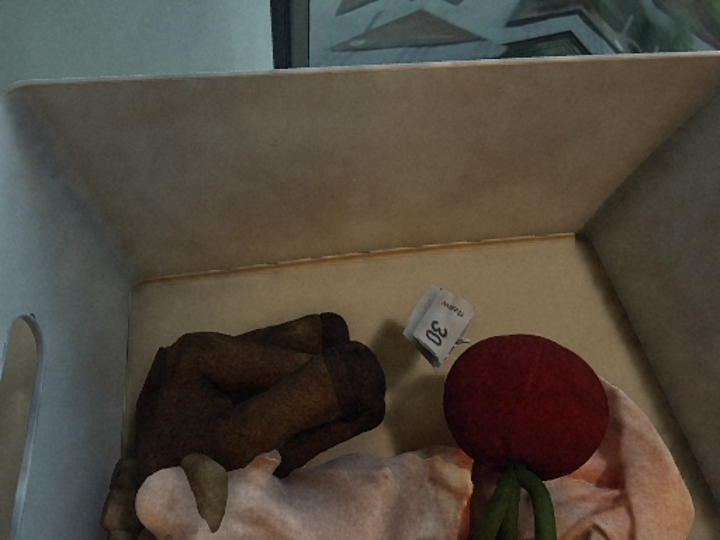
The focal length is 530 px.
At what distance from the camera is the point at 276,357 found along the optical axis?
0.273 metres

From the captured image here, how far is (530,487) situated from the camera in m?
0.244

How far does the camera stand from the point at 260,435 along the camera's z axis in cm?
24.0

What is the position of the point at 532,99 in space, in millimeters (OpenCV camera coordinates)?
(94, -94, 291)

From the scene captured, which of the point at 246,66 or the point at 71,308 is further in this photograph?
the point at 246,66

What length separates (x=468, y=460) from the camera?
273 millimetres

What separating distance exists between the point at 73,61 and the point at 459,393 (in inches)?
37.19

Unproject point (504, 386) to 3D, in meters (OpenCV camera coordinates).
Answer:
(0.065, 0.053, 0.241)

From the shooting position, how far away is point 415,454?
11.13 inches

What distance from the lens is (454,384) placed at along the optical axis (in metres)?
0.261

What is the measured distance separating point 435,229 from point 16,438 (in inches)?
11.37

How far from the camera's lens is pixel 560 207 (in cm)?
38.1

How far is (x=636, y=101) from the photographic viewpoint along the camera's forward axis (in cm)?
30.7

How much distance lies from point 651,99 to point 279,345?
10.26 inches

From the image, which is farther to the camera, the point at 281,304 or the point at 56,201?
the point at 281,304

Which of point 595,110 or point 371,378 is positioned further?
point 595,110

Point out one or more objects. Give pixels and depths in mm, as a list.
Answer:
- brown plush toy (301, 355): 280 mm

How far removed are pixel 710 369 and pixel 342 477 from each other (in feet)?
0.750
